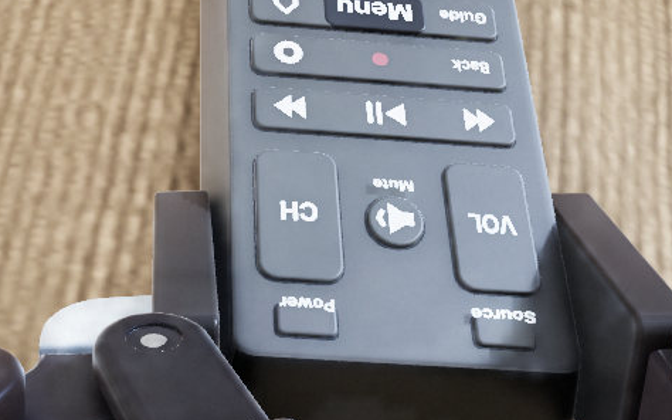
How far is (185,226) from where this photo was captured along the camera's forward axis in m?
0.150

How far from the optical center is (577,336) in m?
0.153

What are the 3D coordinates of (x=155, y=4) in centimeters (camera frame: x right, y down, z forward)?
(-3.2, -3.6, 21.2)

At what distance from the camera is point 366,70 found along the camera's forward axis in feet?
0.549

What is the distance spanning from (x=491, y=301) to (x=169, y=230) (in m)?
0.040

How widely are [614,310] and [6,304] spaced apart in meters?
0.094

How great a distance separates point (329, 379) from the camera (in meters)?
0.145

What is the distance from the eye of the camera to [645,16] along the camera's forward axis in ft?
0.757

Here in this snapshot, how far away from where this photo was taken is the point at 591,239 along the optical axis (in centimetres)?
15.5

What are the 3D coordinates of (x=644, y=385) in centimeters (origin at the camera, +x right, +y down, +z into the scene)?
(3.3, 1.9, 13.8)

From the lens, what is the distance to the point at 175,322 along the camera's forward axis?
0.122m

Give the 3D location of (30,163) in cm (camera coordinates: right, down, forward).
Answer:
(-5.1, -0.8, 19.8)

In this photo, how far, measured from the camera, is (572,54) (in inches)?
8.69

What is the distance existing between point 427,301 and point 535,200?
0.074 feet

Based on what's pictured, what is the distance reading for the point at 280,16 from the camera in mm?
170
